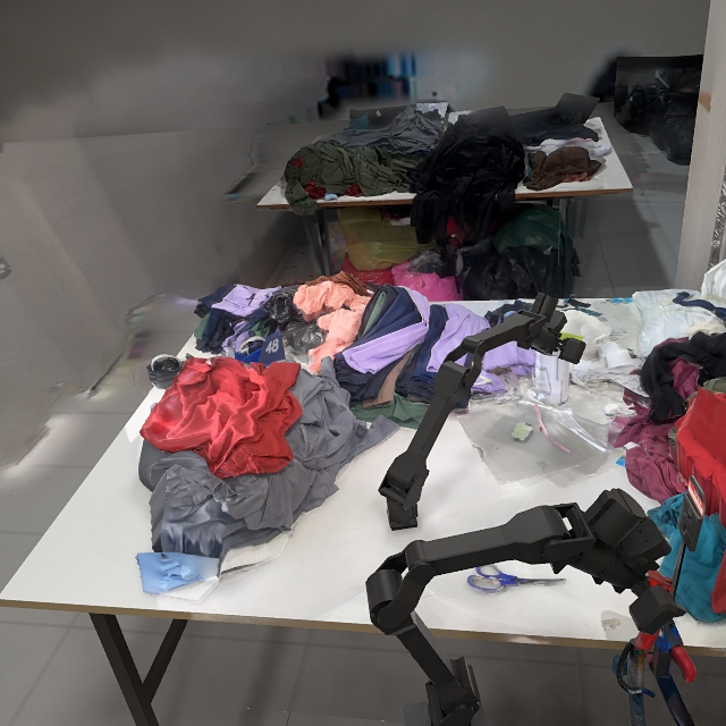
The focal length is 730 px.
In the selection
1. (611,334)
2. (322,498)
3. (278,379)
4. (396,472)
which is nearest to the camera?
(396,472)

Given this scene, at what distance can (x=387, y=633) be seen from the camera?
107.0 cm

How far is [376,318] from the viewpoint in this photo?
227.0 centimetres

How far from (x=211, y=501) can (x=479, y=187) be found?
2409 millimetres

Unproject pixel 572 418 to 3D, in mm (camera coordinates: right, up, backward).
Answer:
(571, -150, -2004)

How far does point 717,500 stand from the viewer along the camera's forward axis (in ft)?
5.107

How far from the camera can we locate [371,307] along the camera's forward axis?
2326 millimetres

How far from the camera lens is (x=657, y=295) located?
2.504 meters

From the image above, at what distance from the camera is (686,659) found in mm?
1263

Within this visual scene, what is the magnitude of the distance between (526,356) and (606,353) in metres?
0.240

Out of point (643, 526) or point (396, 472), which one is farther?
point (396, 472)

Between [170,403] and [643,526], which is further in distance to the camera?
[170,403]

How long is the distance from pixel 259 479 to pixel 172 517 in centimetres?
21.5

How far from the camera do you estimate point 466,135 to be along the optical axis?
361.8cm

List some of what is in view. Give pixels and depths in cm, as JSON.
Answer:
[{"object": "clear plastic bags", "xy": [496, 429], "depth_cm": 199.5}]

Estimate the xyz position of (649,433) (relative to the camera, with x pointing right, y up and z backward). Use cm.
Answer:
(72.3, -17.9, -185.4)

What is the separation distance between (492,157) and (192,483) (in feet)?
7.937

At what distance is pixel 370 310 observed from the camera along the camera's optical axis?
2.329 m
